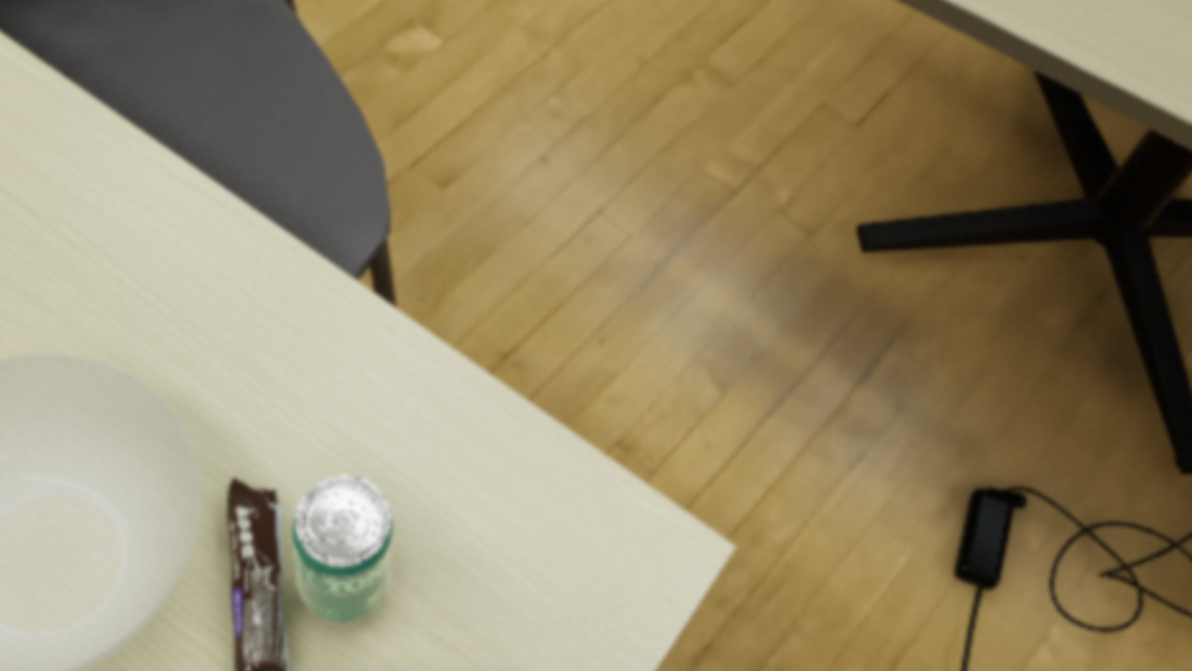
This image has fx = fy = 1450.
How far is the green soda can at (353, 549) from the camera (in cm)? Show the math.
Physical span ≈ 5.5 cm
Endpoints: (293, 549), (389, 549)
Span in pixels = 389 - 293 = 96 px
Distance = focal length * physical span / span in pixels = 1450 * 5.5 / 96 = 83.1 cm
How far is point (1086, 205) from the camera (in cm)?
197.3
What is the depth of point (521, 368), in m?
1.813
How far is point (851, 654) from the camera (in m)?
1.658
